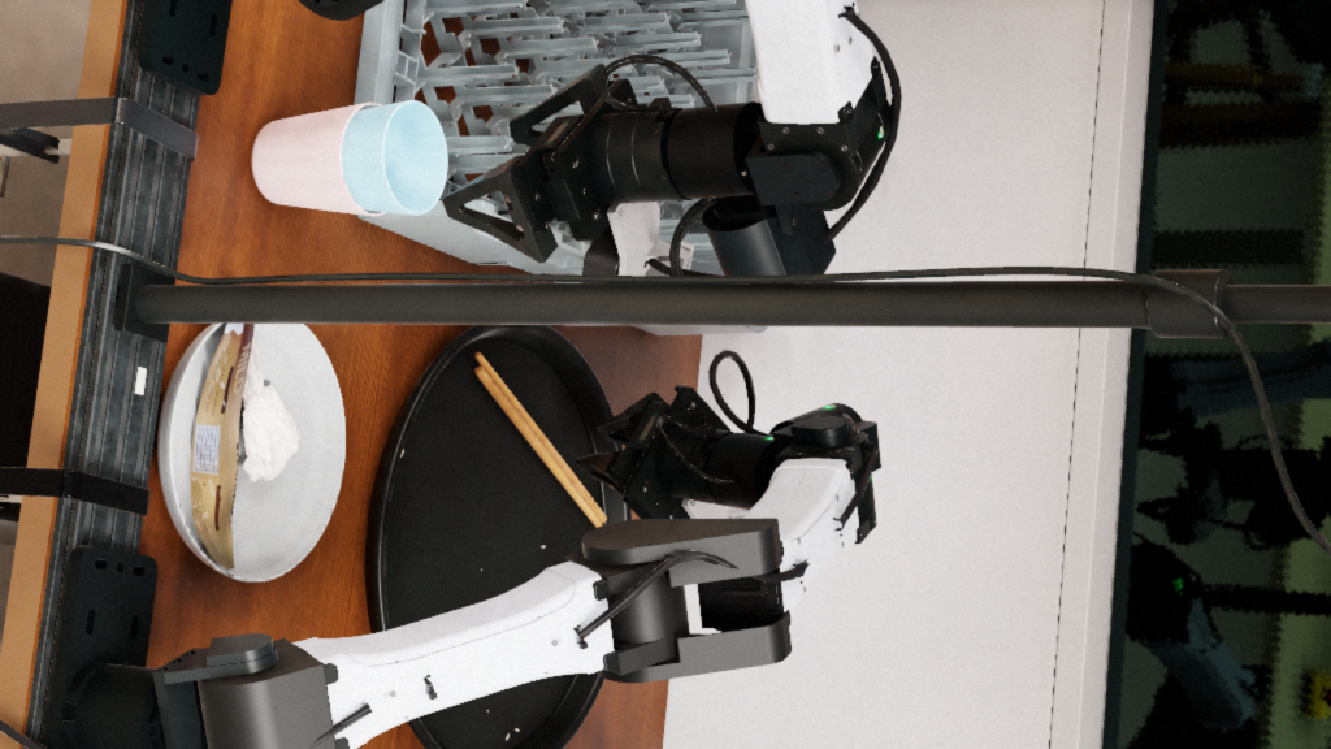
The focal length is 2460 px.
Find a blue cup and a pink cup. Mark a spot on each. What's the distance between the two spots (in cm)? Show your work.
Blue cup: pixel (374, 142), depth ≈ 160.6 cm
Pink cup: pixel (299, 168), depth ≈ 164.0 cm
Gap in the image plane ≈ 5.6 cm
Depth gap = 164.0 - 160.6 = 3.4 cm
Distance = √(gap in the image plane² + depth gap²) = √(5.6² + 3.4²) = 6.6 cm
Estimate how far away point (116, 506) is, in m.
1.503
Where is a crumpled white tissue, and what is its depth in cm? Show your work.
Pixel: (276, 433)
Edges: (270, 479), (272, 386)
Span in pixels = √((272 - 270)² + (479 - 386)²) = 93 px
Real span ≈ 6.3 cm
Distance from the camera = focal length · real span / span in pixels = 2460 · 6.3 / 93 = 166.6 cm
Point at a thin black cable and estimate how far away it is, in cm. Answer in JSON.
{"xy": [1262, 406], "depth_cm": 115.8}
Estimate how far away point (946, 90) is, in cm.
216.7
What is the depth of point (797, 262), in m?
1.534
